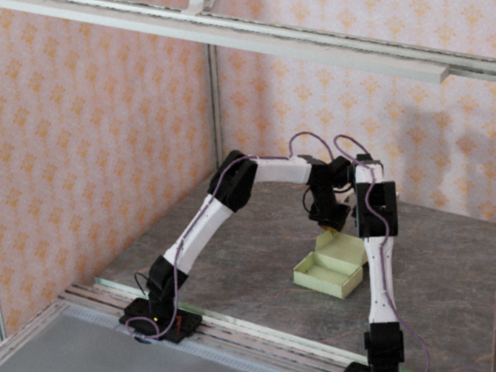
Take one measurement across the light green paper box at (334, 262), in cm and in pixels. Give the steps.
Real span: about 15.7 cm
Edges: (307, 254), (362, 272)
Apparent span = sqrt((362 - 307)^2 + (272 - 254)^2) = 58 px
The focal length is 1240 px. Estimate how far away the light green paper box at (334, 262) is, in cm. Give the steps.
Distance from the camera = focal length * real span / apparent span = 1240 * 15.7 / 58 = 335.7 cm
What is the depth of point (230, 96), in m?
3.693
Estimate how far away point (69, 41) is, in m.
3.051
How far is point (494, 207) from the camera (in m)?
3.394
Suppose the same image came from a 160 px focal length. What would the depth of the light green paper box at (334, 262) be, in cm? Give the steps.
Distance from the camera = focal length * real span / apparent span = 160 * 15.7 / 58 = 43.3 cm
